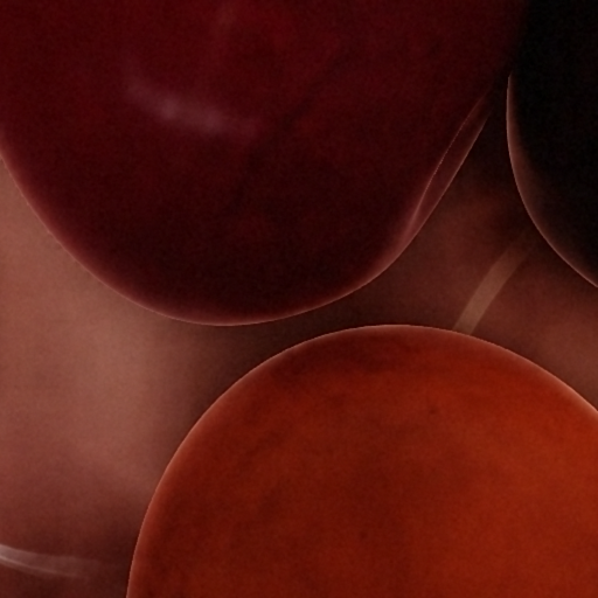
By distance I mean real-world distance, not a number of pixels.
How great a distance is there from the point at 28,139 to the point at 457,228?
0.245ft

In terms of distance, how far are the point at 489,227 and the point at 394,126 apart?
0.194 feet

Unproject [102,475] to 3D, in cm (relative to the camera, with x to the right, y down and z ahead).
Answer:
(-3.6, 3.3, 12.7)

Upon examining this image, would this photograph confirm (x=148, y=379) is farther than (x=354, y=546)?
Yes

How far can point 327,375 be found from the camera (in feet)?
0.266

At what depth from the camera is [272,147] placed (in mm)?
62

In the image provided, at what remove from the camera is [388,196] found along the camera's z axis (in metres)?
0.070

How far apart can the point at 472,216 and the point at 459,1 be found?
60mm

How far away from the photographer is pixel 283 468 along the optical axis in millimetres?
76

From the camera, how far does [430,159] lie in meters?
0.071

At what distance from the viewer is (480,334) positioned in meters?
0.118

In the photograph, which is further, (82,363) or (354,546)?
(82,363)

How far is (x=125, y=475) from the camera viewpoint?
12.6 cm

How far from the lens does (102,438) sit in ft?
0.414

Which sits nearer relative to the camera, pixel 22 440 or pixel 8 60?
pixel 8 60

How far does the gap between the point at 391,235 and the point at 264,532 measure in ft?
0.117

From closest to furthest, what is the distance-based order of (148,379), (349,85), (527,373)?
1. (349,85)
2. (527,373)
3. (148,379)

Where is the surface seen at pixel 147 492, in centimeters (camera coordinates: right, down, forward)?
(-2.8, 3.6, 12.6)

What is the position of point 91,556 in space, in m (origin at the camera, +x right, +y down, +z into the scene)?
(-0.039, 0.048, 0.128)

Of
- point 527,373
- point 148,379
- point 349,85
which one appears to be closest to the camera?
point 349,85

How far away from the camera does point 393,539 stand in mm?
72

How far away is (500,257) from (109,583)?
0.307 ft

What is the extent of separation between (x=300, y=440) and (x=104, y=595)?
0.075 metres
